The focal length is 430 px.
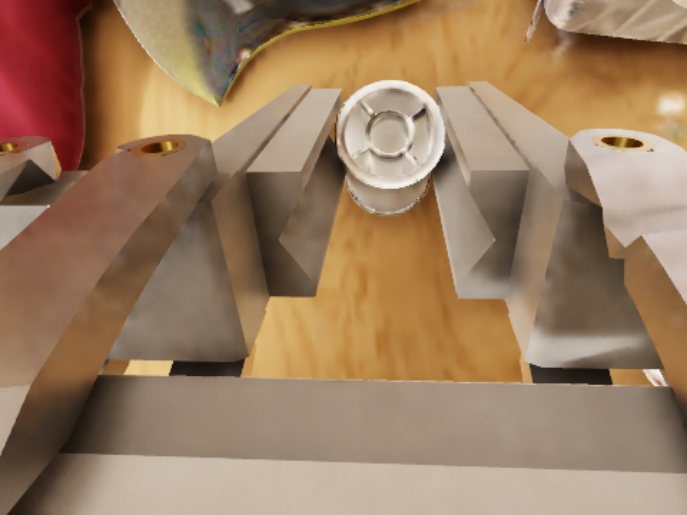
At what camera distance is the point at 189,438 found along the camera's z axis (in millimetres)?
22

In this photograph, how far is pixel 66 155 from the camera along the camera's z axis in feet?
0.41

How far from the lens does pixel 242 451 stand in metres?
0.02

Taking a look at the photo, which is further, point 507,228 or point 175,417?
point 507,228

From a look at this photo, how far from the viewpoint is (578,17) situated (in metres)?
0.11

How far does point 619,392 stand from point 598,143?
1.21 inches

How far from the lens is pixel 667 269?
0.079 feet

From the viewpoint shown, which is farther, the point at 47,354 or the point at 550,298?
the point at 550,298

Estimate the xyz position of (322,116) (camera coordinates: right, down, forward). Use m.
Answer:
(-0.004, -0.027, 0.081)

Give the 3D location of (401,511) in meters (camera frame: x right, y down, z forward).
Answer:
(0.003, 0.011, 0.018)

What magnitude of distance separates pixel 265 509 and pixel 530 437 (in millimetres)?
13

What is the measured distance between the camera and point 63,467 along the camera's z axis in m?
0.02

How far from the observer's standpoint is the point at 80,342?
0.079 feet

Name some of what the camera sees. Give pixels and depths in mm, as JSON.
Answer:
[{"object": "thread spool", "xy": [410, 130], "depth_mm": 92}]

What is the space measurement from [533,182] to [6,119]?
0.13 meters

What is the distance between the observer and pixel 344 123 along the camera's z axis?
9.3cm

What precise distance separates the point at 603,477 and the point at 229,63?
0.446 feet

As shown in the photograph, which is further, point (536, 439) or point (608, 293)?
point (608, 293)
